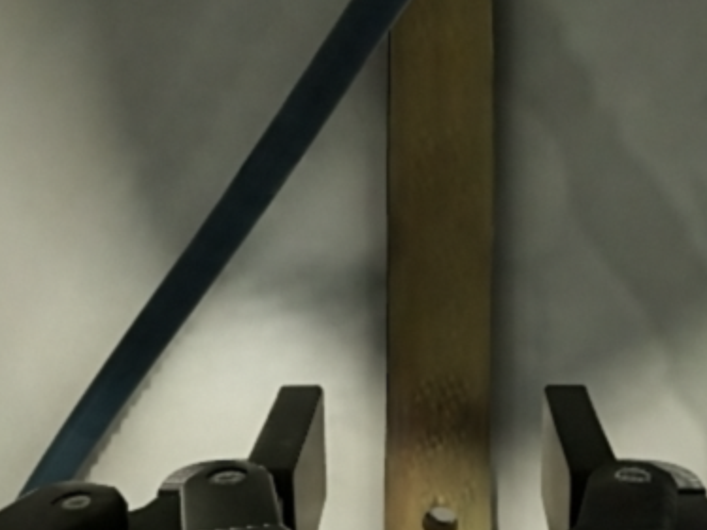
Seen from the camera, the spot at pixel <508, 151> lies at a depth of 22.1 cm.
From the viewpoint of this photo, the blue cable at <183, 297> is 19.4 cm away.
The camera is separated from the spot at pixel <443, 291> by 22.3 cm.
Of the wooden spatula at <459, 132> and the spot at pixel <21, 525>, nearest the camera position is the spot at pixel <21, 525>.
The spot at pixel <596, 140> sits 21.8 cm from the camera.
